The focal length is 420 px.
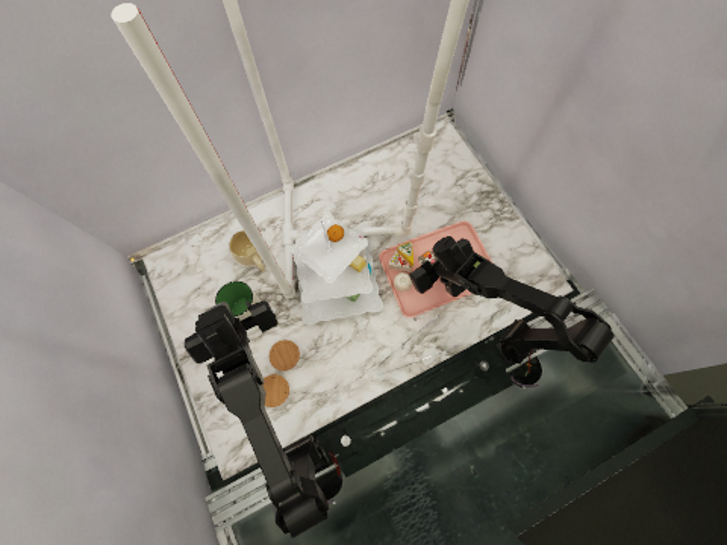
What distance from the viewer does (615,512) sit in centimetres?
105.0

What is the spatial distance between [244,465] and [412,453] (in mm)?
441

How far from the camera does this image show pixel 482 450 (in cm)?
110.9

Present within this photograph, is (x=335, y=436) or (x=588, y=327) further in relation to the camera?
(x=335, y=436)

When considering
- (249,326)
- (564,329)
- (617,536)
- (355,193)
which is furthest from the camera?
(355,193)

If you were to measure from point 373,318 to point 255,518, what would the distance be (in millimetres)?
595

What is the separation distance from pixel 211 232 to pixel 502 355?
952 millimetres

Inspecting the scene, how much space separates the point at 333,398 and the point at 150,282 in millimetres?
674

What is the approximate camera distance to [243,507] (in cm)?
107.4

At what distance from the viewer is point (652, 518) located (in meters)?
1.044

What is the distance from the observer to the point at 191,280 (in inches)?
50.76

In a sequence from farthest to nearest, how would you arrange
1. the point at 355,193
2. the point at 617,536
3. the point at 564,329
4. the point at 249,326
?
the point at 355,193
the point at 617,536
the point at 249,326
the point at 564,329

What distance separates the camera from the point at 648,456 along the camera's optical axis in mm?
1088

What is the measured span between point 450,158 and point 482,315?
54.2 cm

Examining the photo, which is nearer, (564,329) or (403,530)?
(564,329)

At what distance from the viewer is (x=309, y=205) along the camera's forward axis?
1369 mm

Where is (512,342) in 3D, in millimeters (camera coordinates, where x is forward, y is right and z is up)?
(1050, 368, -174)

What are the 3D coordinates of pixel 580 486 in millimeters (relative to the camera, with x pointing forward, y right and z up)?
(1071, 546, -539)

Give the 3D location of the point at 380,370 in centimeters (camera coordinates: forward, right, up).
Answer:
(118.3, 4.8, -27.2)

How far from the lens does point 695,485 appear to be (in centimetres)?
106.4

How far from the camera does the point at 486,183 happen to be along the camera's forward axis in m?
1.379

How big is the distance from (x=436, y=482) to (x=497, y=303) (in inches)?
20.22
